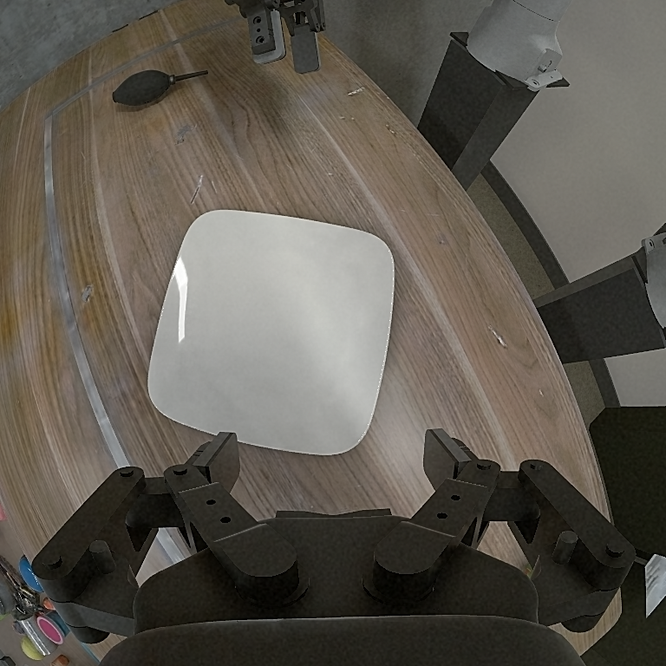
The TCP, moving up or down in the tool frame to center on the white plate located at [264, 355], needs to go 0.02 m up.
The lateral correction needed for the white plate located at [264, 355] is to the left.
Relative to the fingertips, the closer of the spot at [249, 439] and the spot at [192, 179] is the spot at [249, 439].
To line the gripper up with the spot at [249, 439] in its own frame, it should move 0.07 m left and 0.05 m down.
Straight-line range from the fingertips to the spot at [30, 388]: 0.38 m.
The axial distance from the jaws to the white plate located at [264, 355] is 0.15 m.
